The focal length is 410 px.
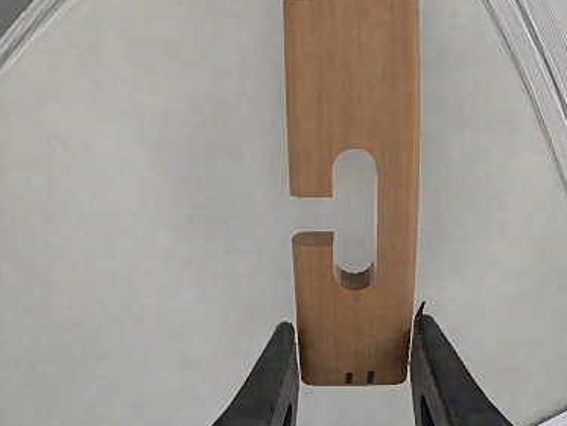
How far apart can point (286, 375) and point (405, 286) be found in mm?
32

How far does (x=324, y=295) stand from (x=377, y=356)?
2.2cm

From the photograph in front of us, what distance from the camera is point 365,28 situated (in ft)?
0.235

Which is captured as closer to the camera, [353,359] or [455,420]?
[455,420]

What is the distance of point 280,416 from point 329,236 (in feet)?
0.133

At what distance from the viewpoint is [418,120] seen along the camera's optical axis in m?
0.077

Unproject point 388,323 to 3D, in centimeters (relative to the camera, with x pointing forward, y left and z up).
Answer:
(9.2, -2.4, -2.6)

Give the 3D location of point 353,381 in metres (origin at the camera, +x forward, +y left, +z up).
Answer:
(0.100, -0.017, -0.044)

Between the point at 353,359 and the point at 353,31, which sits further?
the point at 353,359

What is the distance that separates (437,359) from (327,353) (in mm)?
29

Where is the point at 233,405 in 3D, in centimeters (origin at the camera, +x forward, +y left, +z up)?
(7.1, 1.0, -3.6)

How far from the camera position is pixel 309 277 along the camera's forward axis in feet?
0.298

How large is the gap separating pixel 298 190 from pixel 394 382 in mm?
56

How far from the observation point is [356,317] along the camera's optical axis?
0.093 m

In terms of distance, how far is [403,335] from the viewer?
0.306ft

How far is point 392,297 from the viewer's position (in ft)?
0.295

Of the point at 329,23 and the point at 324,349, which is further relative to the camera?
the point at 324,349

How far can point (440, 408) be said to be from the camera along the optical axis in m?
0.067

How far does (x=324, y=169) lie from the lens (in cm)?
8.2

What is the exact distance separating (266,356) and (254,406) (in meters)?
0.017

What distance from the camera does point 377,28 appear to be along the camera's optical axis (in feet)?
0.234
